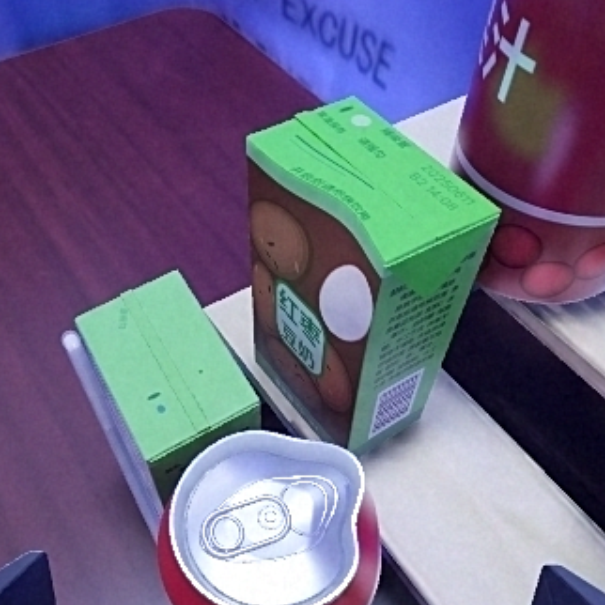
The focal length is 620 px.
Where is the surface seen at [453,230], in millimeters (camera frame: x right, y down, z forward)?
(38, -17, 164)

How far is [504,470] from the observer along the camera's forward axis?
9.21 inches

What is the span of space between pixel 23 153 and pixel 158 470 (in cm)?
34.4

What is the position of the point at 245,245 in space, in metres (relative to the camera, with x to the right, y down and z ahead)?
(-0.037, -0.033, 0.397)

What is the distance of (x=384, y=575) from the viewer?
0.852ft

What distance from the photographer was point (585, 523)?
221mm

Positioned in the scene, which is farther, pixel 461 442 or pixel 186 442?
pixel 461 442

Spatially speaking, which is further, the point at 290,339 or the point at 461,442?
the point at 461,442

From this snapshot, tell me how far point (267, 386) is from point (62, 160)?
280mm

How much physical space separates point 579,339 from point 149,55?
0.456 metres

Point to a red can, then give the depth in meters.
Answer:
(239, 560), 0.153 meters

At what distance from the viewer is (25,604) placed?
0.092m

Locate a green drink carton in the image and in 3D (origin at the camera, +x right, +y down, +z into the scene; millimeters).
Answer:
(333, 247), at (8, -14, 177)

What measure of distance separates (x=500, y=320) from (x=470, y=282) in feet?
0.609

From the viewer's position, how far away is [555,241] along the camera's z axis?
0.186 metres

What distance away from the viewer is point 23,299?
1.179ft

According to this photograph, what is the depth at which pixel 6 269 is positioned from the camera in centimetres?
37.5

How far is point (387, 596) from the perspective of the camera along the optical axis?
25.4cm
